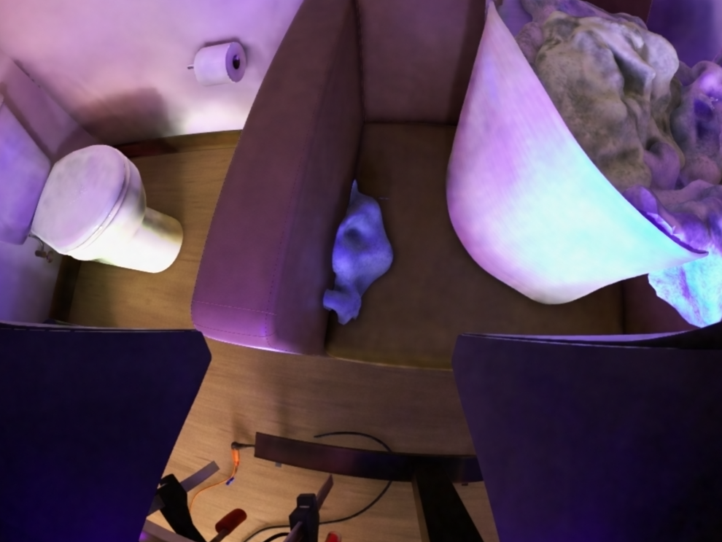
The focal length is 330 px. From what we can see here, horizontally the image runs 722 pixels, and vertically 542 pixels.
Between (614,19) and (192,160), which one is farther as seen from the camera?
(192,160)

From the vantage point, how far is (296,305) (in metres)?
0.364

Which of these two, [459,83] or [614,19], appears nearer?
[614,19]

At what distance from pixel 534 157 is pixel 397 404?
2.696ft

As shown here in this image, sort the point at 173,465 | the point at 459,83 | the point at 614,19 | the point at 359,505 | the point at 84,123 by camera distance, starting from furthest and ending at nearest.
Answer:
the point at 84,123, the point at 173,465, the point at 359,505, the point at 459,83, the point at 614,19

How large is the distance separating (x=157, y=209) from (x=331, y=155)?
112.3cm

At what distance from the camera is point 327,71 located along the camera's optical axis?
0.381 metres

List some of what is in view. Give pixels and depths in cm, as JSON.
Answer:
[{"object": "crumpled blue rag", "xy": [356, 232], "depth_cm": 52.0}, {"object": "toilet paper roll", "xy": [217, 67], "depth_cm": 68.5}, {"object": "white laundry basket", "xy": [561, 236], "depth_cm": 27.1}]

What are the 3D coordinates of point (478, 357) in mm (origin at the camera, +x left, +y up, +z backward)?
(-27, -20, -70)

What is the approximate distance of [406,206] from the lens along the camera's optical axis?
575 mm

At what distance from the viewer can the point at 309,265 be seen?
0.398 m

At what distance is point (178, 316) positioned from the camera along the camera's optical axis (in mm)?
1054

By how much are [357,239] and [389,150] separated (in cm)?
22.5

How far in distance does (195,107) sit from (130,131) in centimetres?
43.2

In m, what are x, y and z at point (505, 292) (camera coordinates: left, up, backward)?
(-0.240, -0.036, -0.512)

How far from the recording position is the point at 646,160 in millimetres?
237

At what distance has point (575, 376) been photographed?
35 millimetres

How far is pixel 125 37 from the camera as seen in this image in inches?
25.08
